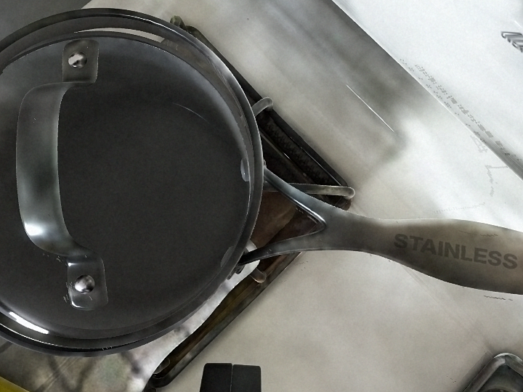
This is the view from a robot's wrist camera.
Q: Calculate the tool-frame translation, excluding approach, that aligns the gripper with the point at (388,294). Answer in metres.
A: It's 0.116 metres to the right and 0.109 metres down in the gripper's frame.
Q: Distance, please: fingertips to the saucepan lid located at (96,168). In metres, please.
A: I estimate 0.112 metres.
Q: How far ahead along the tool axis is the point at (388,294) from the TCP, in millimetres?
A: About 171 millimetres along the axis.
